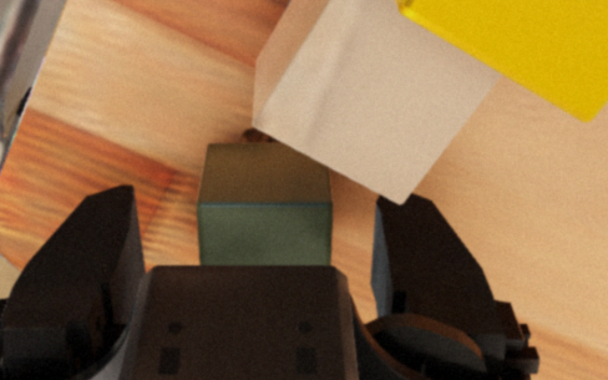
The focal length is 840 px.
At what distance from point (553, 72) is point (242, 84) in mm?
104

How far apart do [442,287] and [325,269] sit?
4.1 cm

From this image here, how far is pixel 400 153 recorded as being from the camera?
13.8cm

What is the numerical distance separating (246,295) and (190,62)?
9.3 cm

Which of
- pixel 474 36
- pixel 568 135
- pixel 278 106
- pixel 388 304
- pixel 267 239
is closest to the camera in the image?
pixel 474 36

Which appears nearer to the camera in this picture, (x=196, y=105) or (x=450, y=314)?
(x=450, y=314)

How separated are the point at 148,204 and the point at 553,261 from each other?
10.6cm

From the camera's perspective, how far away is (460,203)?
0.695 ft

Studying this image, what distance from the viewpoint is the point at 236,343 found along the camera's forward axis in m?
0.103

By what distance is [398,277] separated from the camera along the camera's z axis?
0.503ft

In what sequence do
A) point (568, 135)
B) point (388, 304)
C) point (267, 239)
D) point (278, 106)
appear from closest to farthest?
point (278, 106), point (388, 304), point (267, 239), point (568, 135)

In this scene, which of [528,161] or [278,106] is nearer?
[278,106]

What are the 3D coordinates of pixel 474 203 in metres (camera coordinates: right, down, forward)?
(0.043, 0.003, 0.212)

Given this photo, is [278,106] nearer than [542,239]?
Yes

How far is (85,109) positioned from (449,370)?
0.355 ft

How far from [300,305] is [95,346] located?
0.052m

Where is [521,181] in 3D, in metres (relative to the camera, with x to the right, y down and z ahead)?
(0.054, -0.002, 0.209)

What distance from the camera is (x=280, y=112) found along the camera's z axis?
0.134 metres

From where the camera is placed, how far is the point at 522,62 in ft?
0.326

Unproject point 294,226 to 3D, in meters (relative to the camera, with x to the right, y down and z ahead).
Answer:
(-0.002, 0.008, 0.179)

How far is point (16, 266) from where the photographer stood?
219mm

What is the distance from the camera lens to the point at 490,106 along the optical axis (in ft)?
0.650

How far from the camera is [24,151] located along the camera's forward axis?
7.94 inches
